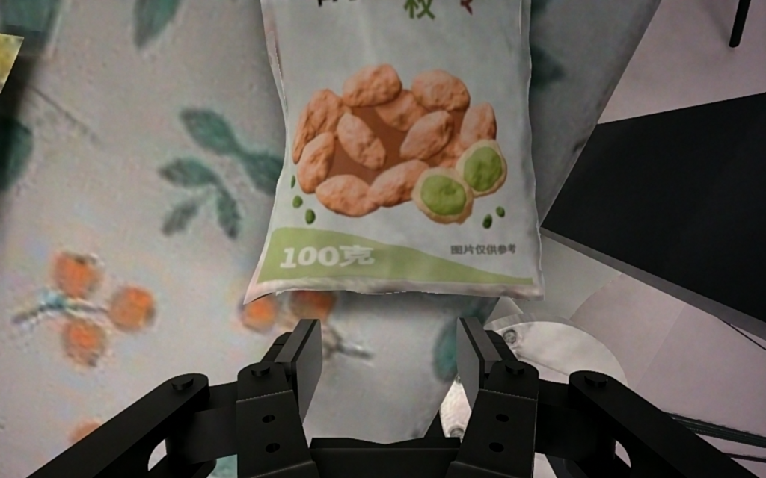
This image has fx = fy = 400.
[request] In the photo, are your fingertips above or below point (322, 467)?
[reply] The fingertips appear above point (322, 467) in the photo.
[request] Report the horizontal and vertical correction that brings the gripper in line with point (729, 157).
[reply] The end effector points straight at point (729, 157) after shifting 0.227 metres to the right and 0.072 metres up.
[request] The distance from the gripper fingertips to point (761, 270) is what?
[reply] From the end effector fingertips to point (761, 270) it is 0.207 metres.
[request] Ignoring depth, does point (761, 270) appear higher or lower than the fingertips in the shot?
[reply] In the shot, point (761, 270) appears higher than the fingertips.
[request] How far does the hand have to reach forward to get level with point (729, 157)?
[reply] Along where the gripper points, the separation between its tips and point (729, 157) is 0.139 metres.
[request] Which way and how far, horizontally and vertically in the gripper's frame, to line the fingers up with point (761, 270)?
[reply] In the gripper's own frame, pointing the fingers straight at point (761, 270) calls for a shift of 0.195 metres to the right and 0.012 metres up.
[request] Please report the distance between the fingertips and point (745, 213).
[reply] Right now, point (745, 213) is 0.235 metres from the gripper tips.
